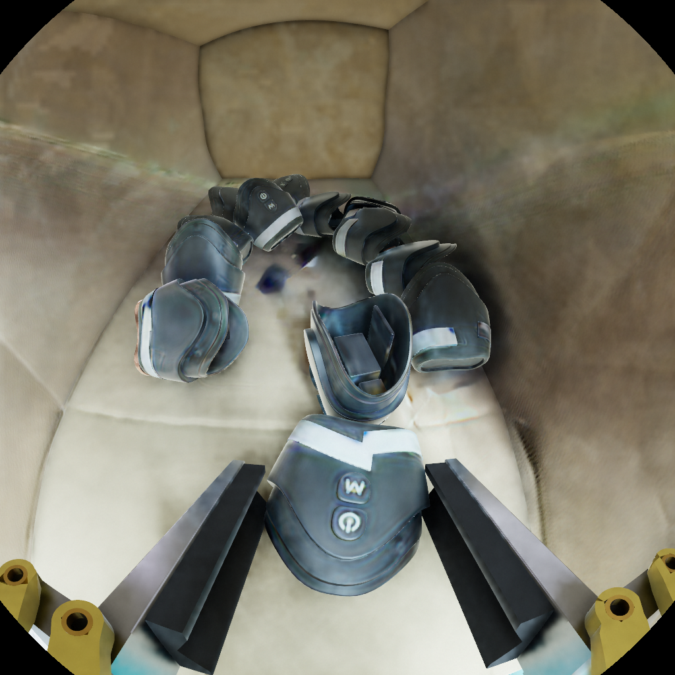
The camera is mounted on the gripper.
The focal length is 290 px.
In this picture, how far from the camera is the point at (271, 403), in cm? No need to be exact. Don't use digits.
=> fifteen centimetres
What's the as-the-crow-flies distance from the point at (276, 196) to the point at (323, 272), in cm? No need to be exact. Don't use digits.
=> eight centimetres
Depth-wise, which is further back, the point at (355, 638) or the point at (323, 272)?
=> the point at (323, 272)
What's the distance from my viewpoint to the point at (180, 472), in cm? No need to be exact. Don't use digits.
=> twelve centimetres
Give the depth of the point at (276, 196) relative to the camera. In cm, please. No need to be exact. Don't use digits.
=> twenty-three centimetres
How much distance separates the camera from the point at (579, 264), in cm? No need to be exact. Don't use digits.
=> ten centimetres
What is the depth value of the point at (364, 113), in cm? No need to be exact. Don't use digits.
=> thirty-six centimetres
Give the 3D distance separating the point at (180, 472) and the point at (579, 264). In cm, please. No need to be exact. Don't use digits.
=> twenty-one centimetres
